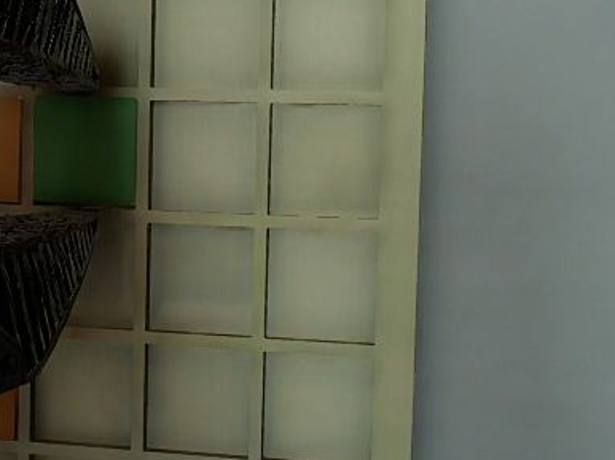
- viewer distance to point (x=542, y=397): 19 centimetres
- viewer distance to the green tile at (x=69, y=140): 20 centimetres
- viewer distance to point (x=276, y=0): 19 centimetres
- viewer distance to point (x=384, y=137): 19 centimetres
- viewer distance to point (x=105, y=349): 21 centimetres
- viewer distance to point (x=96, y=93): 20 centimetres
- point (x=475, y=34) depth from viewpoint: 19 centimetres
